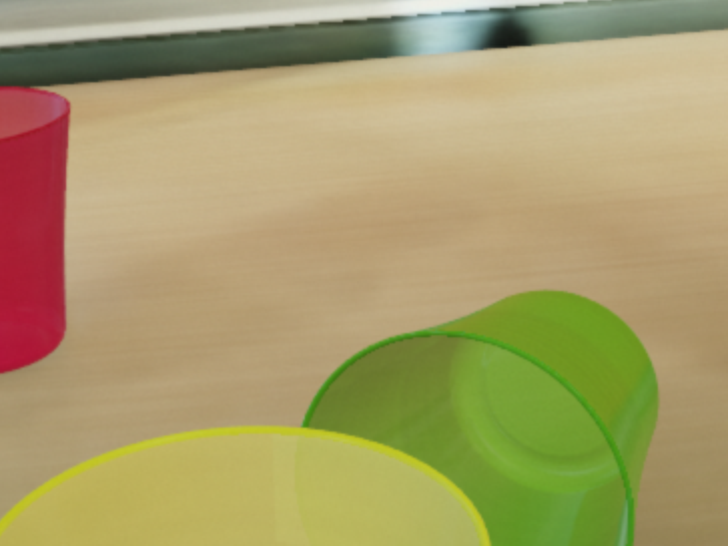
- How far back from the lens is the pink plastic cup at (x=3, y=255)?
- 434 mm.
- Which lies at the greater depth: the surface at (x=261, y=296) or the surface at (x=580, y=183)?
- The surface at (x=580, y=183).
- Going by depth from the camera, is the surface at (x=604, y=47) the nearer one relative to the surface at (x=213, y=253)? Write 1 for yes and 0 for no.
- 0
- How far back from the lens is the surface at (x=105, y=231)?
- 582 mm.
